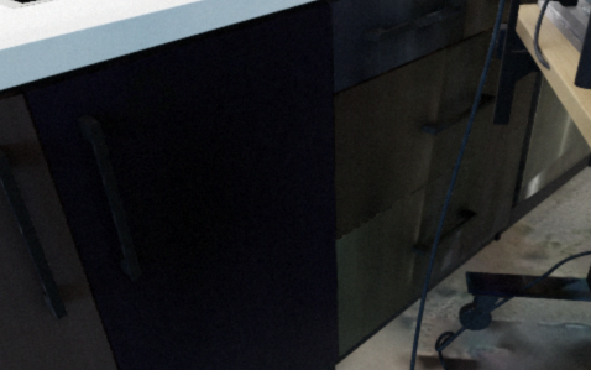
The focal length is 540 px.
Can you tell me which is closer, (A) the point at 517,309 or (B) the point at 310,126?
(B) the point at 310,126

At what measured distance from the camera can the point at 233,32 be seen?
2.347ft

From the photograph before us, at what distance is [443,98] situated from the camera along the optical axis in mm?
1128

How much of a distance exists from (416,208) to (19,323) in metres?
0.843

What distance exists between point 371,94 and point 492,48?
0.681ft

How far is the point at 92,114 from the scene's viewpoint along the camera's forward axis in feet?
2.024

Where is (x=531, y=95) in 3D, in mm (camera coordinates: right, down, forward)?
(599, -225, 1410)

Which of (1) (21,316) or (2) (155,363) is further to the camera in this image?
(2) (155,363)

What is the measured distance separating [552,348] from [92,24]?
1223 mm

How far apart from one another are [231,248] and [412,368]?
1.542ft

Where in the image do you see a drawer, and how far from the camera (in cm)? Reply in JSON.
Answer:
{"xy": [390, 15], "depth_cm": 92.3}

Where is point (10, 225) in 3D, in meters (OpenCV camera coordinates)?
(-0.324, 0.046, 0.592)

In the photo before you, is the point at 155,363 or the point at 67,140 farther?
the point at 155,363

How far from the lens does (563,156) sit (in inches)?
65.62

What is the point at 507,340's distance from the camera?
1.312 metres

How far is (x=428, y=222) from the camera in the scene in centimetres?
127.1

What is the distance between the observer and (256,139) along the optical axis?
2.651 feet

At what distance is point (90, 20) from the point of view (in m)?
0.610
